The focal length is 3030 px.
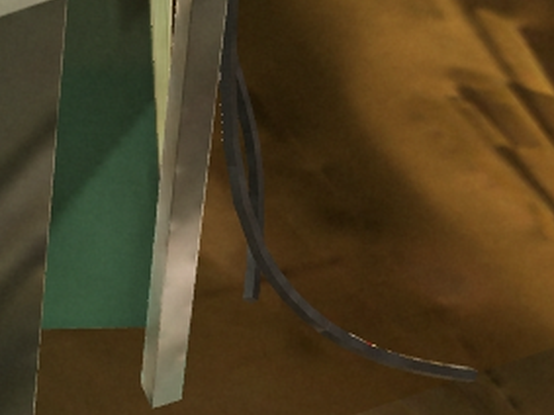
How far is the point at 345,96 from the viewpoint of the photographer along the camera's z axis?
85.40 inches

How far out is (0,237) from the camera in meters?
0.959

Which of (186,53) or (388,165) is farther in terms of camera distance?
(388,165)

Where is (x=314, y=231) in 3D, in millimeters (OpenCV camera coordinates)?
(25, 17, 2067)

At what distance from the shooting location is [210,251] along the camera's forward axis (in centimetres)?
205.4

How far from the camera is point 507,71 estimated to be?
2188 mm

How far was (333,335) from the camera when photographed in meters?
1.078

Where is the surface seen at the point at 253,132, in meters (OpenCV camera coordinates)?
(-0.008, -0.027, 1.083)

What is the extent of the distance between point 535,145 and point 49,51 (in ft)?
4.157

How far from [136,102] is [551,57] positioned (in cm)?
121.5

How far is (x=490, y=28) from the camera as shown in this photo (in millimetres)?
2224

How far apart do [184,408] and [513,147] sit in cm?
33.5

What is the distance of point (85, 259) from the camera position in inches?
42.16

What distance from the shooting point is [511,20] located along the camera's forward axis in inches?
87.78

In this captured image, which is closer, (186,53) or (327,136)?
(186,53)

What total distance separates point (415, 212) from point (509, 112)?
0.125 meters

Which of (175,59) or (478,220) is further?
(478,220)
